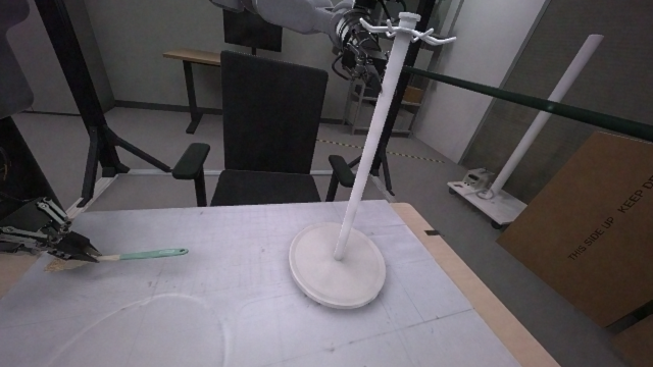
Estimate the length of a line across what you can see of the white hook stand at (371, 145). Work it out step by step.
Physical size ≈ 44.7 cm
Edges: (325, 305), (411, 13)
Apparent size = √((411 - 325)² + (305 - 13)²) = 304 px
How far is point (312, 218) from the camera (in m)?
0.605
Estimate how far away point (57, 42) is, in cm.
113.6
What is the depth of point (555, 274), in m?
1.368
